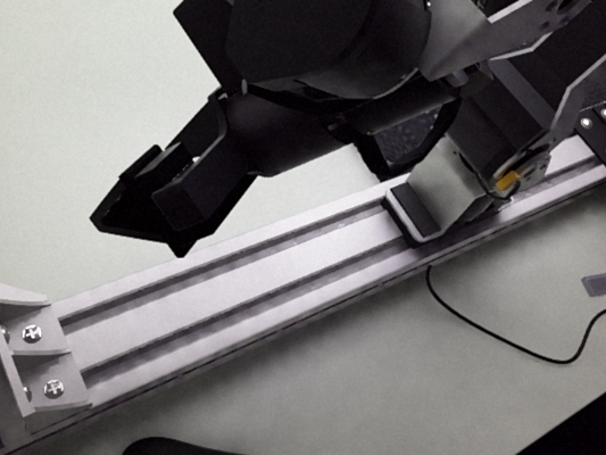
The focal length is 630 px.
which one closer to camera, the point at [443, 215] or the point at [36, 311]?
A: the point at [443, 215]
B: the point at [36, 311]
B

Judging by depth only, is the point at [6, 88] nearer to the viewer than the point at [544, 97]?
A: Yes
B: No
B

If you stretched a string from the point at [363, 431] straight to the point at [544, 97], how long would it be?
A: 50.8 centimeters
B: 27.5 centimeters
B

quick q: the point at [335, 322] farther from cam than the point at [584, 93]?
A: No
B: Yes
B

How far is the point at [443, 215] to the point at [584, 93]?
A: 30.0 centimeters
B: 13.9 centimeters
B

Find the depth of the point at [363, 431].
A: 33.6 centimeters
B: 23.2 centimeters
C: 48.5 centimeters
C

